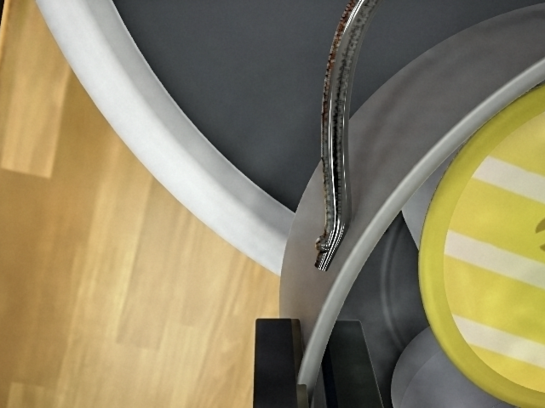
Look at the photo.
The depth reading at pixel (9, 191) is thirty-eight centimetres.
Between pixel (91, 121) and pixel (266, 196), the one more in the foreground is pixel (266, 196).
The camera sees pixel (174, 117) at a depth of seventeen centimetres.
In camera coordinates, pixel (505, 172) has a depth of nine centimetres.
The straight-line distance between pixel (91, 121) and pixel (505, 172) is thirty-one centimetres.
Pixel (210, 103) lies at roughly eighteen centimetres from the camera.
